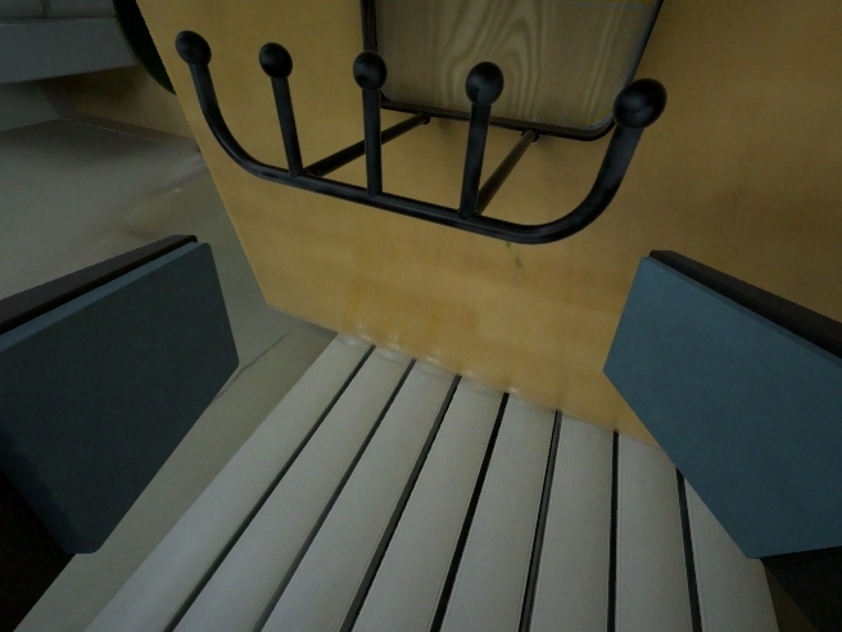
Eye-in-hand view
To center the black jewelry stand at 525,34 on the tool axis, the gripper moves 7.4 centimetres right and 9.5 centimetres up.
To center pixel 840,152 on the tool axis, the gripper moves 27.0 centimetres right and 2.3 centimetres up.
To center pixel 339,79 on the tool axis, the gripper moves 7.6 centimetres left and 8.0 centimetres up.
